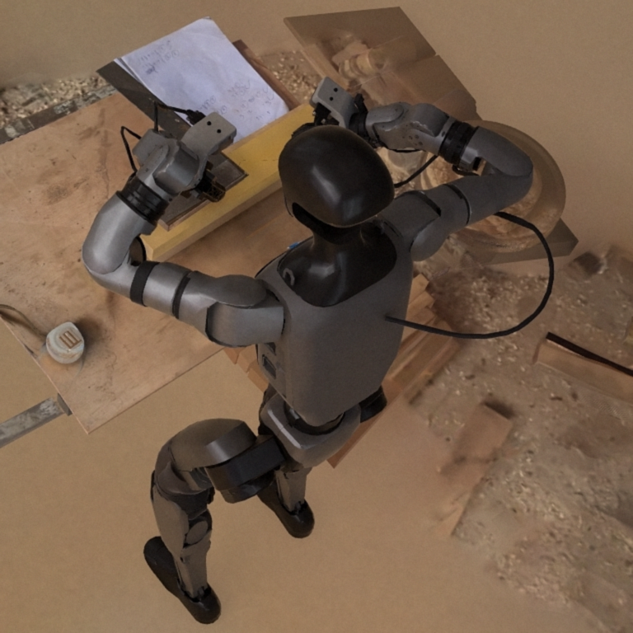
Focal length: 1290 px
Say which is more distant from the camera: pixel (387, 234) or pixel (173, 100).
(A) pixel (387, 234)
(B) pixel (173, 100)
(B) pixel (173, 100)
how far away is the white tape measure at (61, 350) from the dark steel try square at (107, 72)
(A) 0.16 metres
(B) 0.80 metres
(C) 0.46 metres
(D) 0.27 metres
(C) 0.46 metres
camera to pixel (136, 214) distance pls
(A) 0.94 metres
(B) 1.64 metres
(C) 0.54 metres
(B) 1.64 metres
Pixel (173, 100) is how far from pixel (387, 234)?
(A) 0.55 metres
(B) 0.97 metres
(A) 0.55 metres
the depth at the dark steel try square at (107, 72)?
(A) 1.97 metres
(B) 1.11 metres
(A) 1.97 metres
